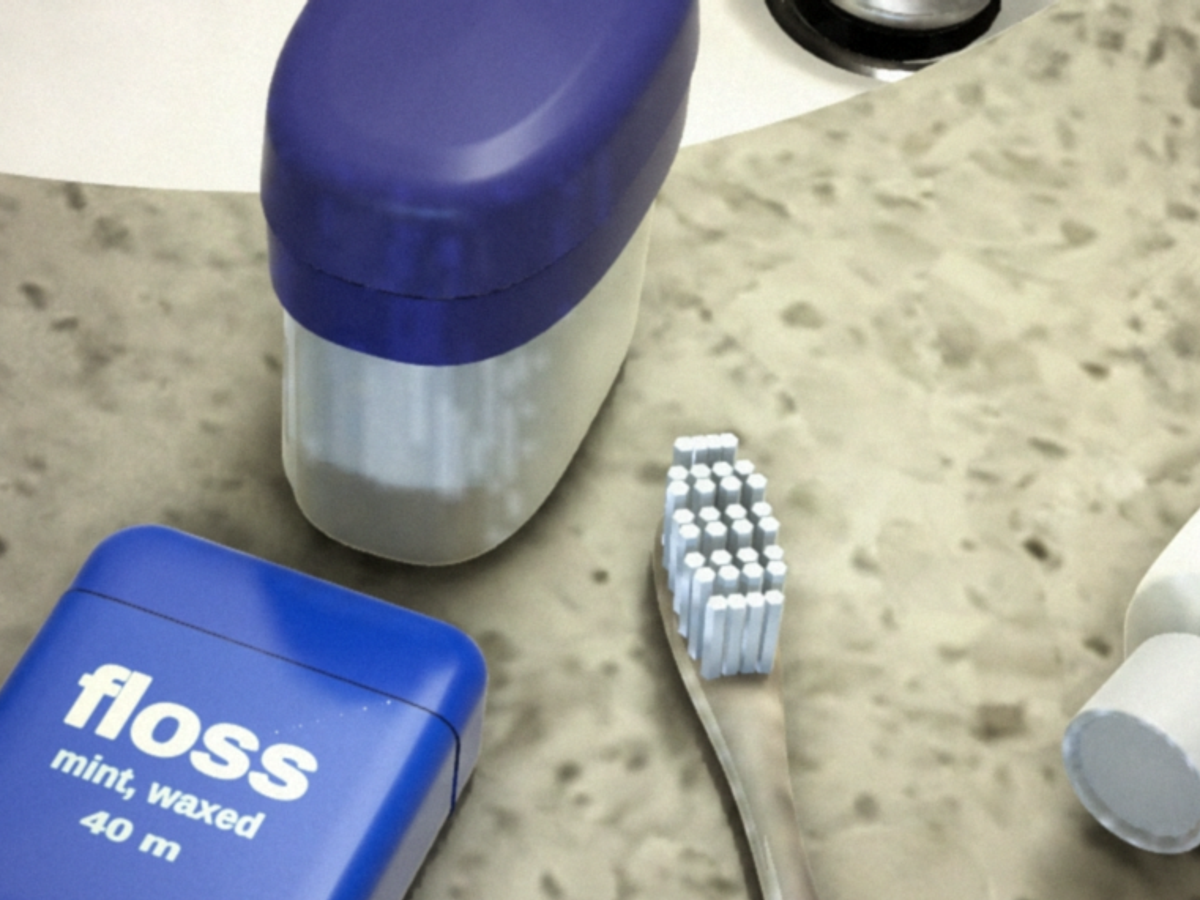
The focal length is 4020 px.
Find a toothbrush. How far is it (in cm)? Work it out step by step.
Pixel: (697, 536)
Opposite edges: (707, 435), (748, 838)
Size in the image = √((748 − 707)² + (838 − 435)²) = 405 px
Actual size ≈ 4.2 cm
Distance from the camera = focal length × actual size / size in the image = 4020 × 4.2 / 405 = 41.7 cm
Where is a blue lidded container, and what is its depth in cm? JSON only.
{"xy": [418, 144], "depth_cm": 36.7}
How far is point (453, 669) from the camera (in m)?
0.377
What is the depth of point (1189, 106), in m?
0.469
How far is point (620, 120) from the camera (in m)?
0.376
